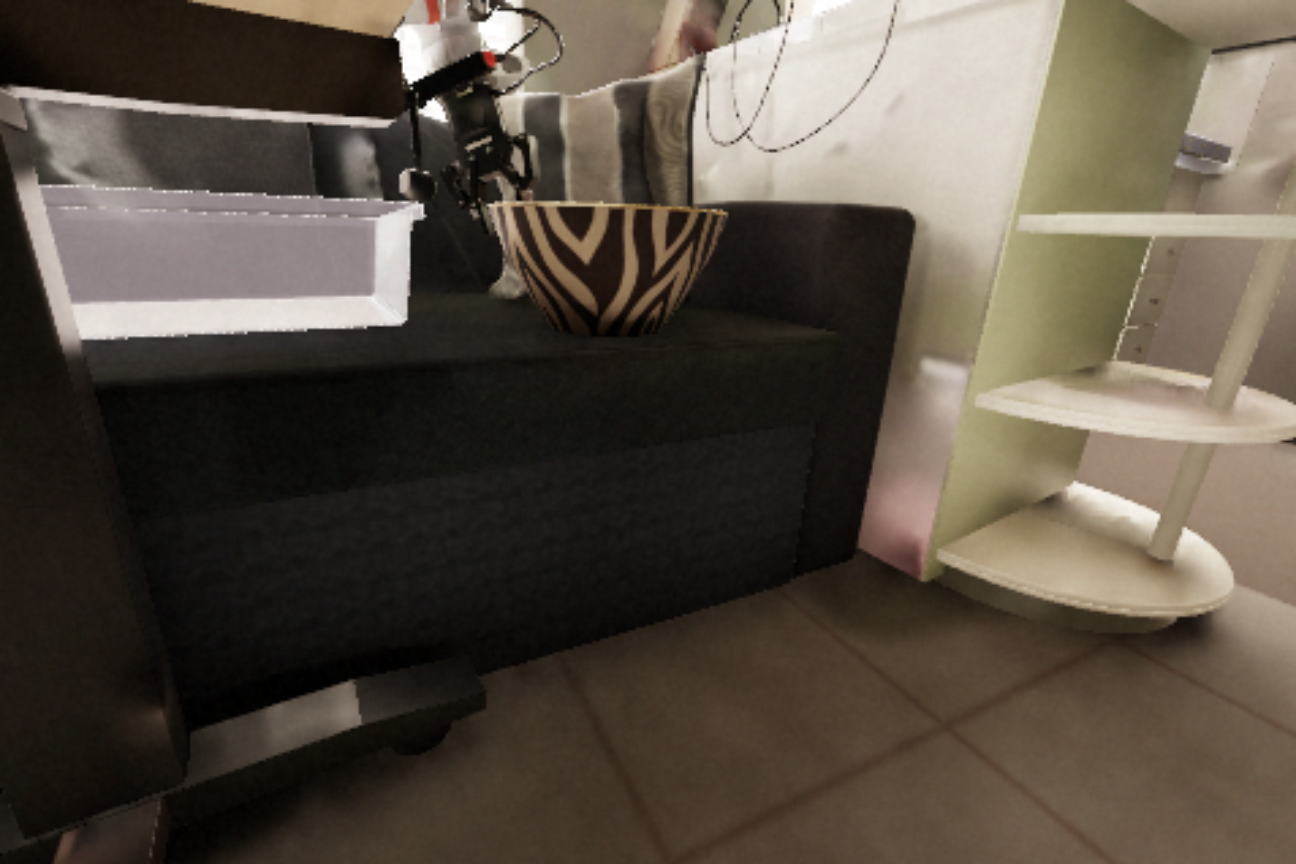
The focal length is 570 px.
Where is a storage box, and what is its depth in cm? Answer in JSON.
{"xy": [256, 262], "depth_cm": 64.9}
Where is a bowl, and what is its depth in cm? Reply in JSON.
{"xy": [623, 292], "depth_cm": 67.6}
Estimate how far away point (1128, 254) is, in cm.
104.4
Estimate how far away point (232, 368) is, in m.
0.519
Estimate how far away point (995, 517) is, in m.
1.065
